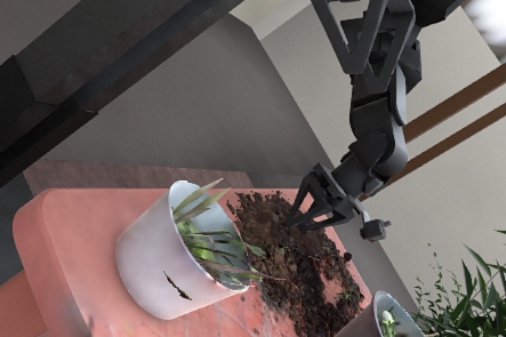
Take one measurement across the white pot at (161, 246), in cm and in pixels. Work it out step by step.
Physical span ≈ 10.4 cm
Edges: (156, 202), (217, 301)
Span in the image = √((217 − 156)² + (301 − 202)²) = 116 px
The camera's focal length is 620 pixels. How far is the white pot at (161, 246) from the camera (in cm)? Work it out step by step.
Distance = focal length × physical span ÷ span in the image = 620 × 10.4 ÷ 116 = 55.6 cm
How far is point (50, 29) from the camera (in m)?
0.843
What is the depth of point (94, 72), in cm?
85.8
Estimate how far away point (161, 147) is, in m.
2.575
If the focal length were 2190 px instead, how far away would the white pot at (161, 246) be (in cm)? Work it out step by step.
Distance = focal length × physical span ÷ span in the image = 2190 × 10.4 ÷ 116 = 196.3 cm
